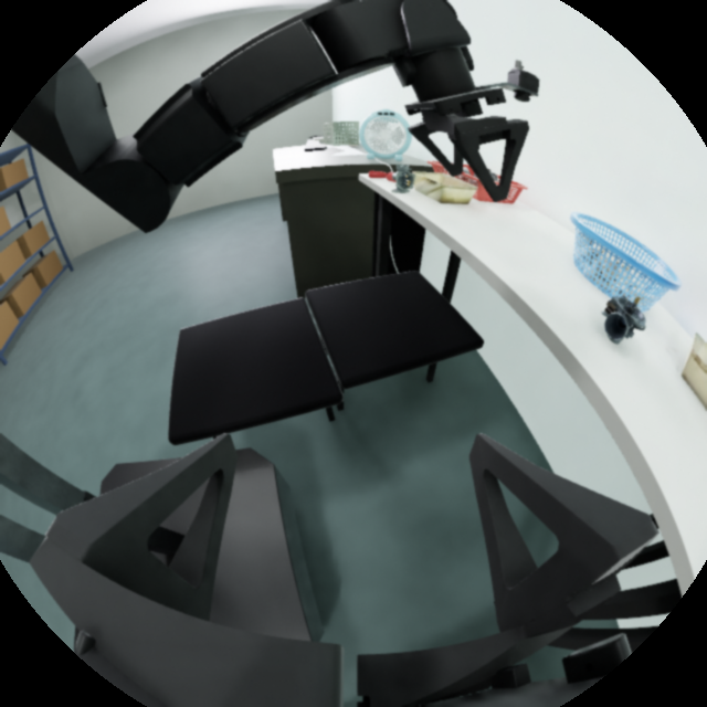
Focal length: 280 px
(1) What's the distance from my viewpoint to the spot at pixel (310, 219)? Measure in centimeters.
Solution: 125.6 cm.
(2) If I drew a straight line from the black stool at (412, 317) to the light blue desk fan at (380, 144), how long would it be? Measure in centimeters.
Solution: 100.9 cm.
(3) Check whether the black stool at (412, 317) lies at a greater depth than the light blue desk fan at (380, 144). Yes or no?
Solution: No.
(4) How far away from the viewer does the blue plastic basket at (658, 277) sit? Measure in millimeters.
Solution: 251 mm.
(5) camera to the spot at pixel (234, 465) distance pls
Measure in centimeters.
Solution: 10.5 cm.
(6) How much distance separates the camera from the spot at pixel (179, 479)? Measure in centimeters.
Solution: 6.6 cm.
